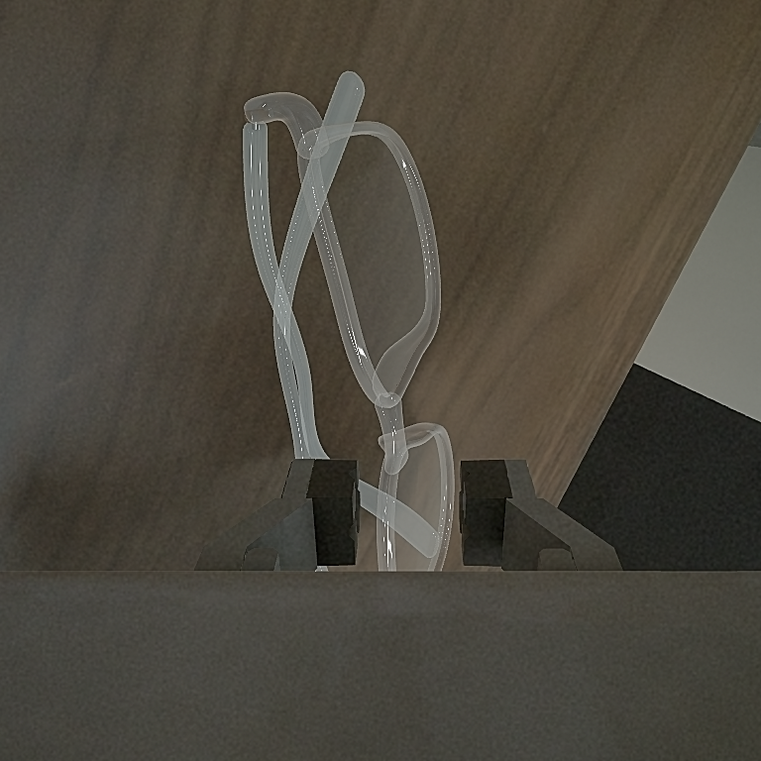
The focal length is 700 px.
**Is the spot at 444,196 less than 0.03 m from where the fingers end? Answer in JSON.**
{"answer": false}

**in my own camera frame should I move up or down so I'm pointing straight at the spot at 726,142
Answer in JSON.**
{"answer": "up"}

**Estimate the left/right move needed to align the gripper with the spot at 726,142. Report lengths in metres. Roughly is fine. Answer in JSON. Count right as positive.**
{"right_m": 0.10}

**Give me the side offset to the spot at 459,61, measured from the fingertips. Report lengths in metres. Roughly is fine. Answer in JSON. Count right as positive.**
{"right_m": 0.01}

